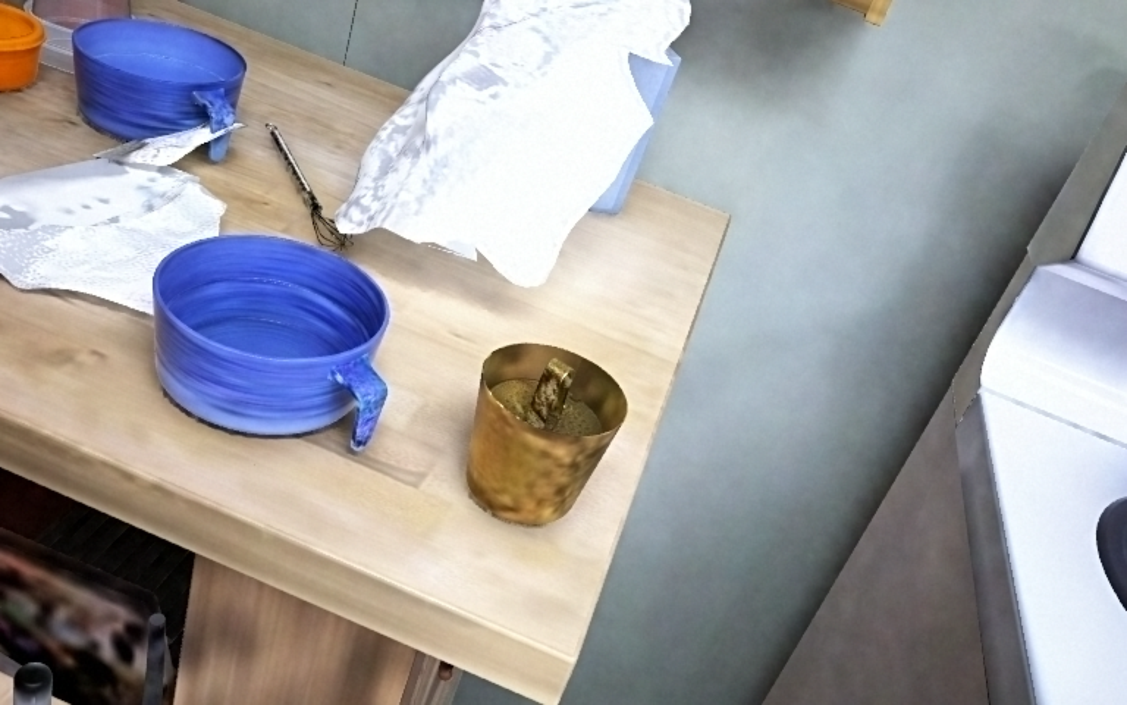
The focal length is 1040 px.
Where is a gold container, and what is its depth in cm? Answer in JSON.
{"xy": [546, 475], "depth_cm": 45.6}
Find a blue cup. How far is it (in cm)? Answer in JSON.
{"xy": [228, 298], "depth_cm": 53.2}
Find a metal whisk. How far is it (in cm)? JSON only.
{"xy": [298, 178], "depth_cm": 68.8}
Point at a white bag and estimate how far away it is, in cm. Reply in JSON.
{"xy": [477, 159], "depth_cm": 60.1}
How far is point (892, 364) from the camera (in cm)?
92.7
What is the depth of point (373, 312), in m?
0.520
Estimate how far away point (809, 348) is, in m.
0.939
